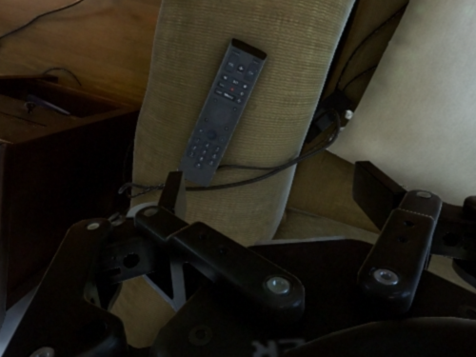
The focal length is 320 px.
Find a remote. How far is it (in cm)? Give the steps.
Position in the image: (247, 57)
Edges: (190, 180), (250, 45)
Size in pixels = √((250 - 190)² + (180 - 45)²) = 148 px
Actual size ≈ 17.8 cm
Depth = focal length × actual size / size in pixels = 320 × 17.8 / 148 = 38.5 cm
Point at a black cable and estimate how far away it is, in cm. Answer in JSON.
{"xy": [208, 188], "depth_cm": 42.6}
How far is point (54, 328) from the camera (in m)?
0.069
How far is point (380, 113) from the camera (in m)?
0.510
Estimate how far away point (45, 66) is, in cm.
121.2
